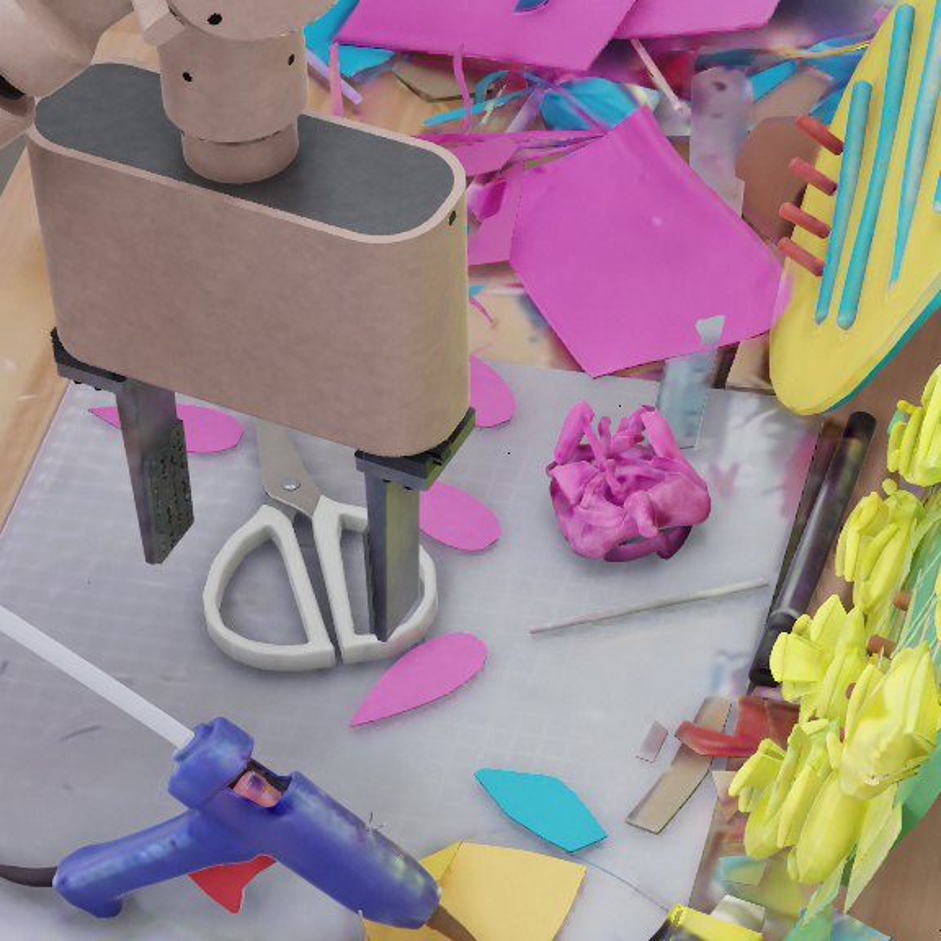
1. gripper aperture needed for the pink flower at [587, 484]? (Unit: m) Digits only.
0.06
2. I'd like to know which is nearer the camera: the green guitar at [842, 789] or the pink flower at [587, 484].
green guitar
